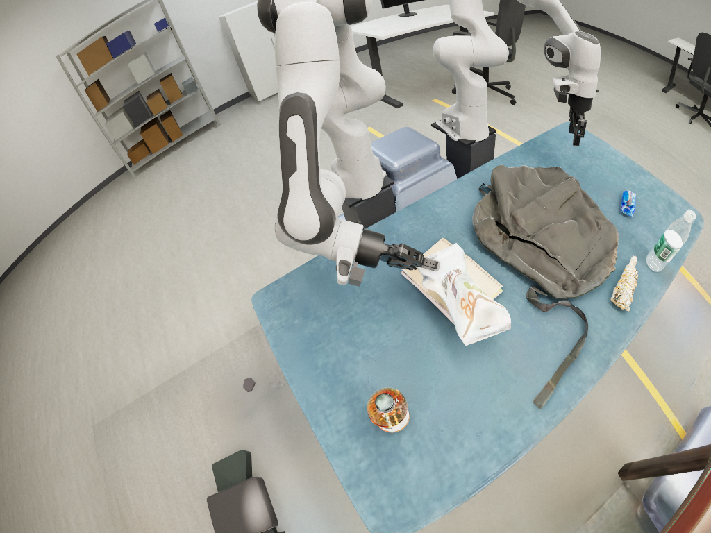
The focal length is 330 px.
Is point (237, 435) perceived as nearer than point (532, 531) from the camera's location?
No

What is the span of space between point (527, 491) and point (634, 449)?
555 mm

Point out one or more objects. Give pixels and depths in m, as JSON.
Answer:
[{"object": "clear water bottle", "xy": [653, 258], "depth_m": 0.644}, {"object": "white snack bag", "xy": [487, 317], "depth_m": 0.616}, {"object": "tea bottle", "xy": [401, 413], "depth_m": 0.490}, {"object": "backpack", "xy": [576, 252], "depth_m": 0.733}]

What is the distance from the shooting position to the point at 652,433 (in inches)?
36.69

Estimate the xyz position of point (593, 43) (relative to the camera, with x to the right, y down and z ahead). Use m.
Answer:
(0.607, -0.570, 0.551)

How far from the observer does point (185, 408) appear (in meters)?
1.490

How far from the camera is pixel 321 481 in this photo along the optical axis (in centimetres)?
118.8

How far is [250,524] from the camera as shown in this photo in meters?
1.040

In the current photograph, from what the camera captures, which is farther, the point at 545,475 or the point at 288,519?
the point at 288,519

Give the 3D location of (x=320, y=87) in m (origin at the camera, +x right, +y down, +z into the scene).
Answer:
(-0.055, -0.283, 0.467)

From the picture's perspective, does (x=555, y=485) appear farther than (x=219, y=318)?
No

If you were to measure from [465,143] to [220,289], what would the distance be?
5.240ft

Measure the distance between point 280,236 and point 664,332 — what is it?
1894 millimetres

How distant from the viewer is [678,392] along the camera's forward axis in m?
0.979

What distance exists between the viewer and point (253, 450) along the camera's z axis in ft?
4.314

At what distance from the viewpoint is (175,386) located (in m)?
1.578

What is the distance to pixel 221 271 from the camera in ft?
6.605

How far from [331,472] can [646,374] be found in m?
1.551
